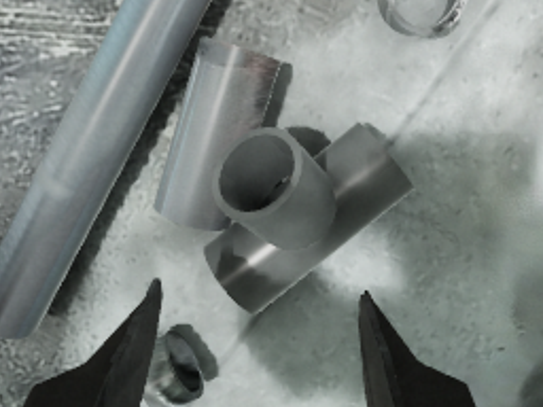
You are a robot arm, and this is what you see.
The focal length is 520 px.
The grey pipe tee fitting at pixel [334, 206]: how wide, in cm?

6.2 centimeters

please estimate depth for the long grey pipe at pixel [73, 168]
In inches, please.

5.9 inches

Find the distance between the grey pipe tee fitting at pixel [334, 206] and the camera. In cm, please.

14.8 centimeters

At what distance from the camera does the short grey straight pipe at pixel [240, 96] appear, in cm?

14.6 centimeters

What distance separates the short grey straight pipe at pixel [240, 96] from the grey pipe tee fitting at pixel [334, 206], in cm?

4.1 centimeters

